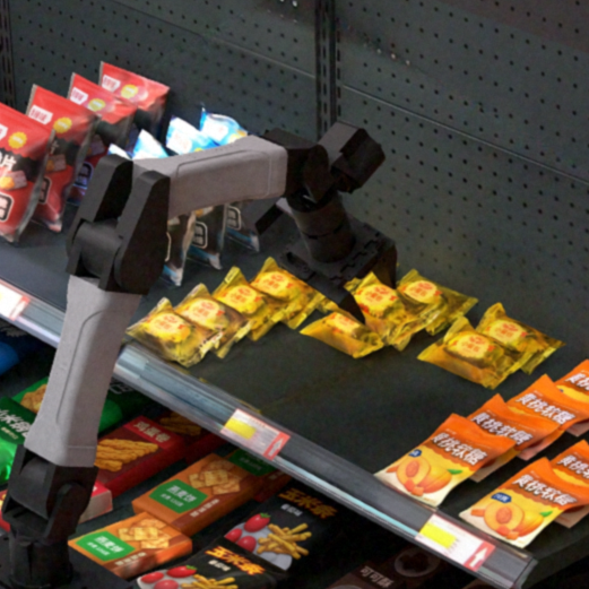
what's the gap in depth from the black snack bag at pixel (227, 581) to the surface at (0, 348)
~0.56 m
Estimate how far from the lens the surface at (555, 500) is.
~2.90 m
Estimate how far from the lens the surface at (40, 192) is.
~3.56 m
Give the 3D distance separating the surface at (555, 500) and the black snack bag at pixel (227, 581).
~0.58 m
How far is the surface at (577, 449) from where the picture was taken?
~3.01 m
